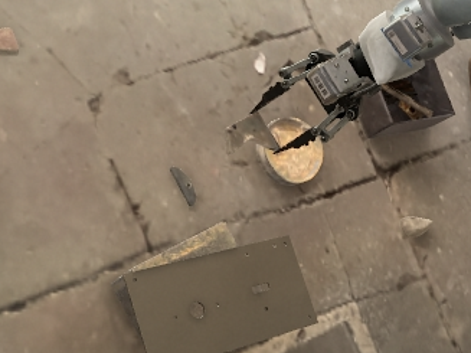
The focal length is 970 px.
- Can you estimate how far the flat metal plate at pixel <281, 265> is from the grey block at pixel <219, 231>? (Unit: centimeters)
= 8.6
- Jaw opening for the flat metal plate at pixel <281, 265>? (Unit: centimeters)
= 10.9
- What's the camera's distance to the grey block at pixel <219, 231>? (Unit: centimeters)
= 111.0
- How far away does the flat metal plate at pixel <281, 265> sit from the point where this was shot? (Unit: centimeters)
= 113.9
